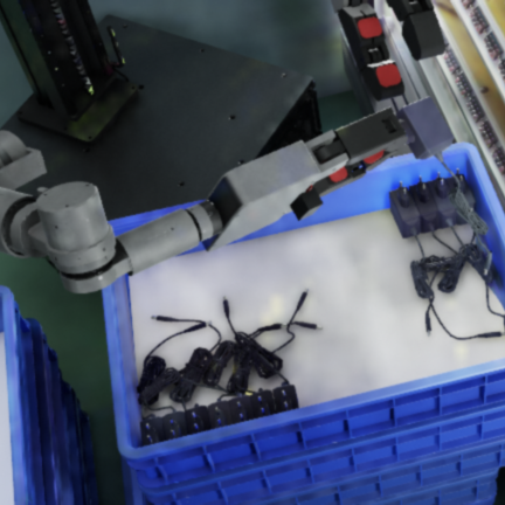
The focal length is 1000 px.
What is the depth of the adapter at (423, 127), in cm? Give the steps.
Physical size: about 8.7 cm
Endpoints: (410, 104), (442, 161)
Size in pixels = sqrt((442 - 410)^2 + (161 - 104)^2) = 65 px
Depth = focal length * physical size / size in pixels = 1000 * 8.7 / 65 = 133.8 cm
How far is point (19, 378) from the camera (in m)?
1.60
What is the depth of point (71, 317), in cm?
220.9
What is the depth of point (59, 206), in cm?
104.6
